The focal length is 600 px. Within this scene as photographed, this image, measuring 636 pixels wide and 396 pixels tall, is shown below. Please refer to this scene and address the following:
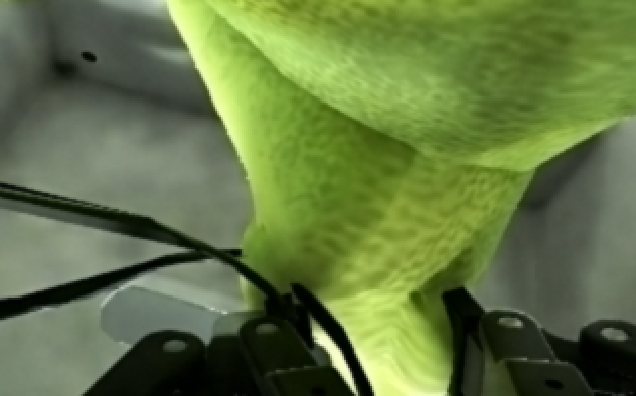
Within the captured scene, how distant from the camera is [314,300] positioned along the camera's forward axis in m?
0.14

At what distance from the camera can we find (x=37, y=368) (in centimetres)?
23.0

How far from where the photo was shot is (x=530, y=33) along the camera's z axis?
0.255ft

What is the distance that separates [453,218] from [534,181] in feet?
0.60

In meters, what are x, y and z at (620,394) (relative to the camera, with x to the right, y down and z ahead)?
(0.059, 0.039, 0.126)

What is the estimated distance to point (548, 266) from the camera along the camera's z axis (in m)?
0.29

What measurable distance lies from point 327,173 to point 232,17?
0.123 ft

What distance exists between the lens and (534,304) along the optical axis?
28.3cm

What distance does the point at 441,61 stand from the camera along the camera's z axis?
0.09 metres

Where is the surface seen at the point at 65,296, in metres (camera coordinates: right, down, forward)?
(-0.041, 0.016, 0.095)

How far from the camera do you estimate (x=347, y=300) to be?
14.5 cm

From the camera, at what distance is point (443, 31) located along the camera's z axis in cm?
7.9

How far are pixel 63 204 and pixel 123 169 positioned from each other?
196mm

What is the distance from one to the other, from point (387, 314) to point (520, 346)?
3.6cm

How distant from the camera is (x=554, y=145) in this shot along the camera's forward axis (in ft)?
0.44

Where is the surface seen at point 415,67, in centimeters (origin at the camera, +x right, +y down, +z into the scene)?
(1.4, -1.9, 9.0)

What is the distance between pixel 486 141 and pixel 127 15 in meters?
0.22

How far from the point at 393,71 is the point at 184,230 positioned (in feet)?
0.65
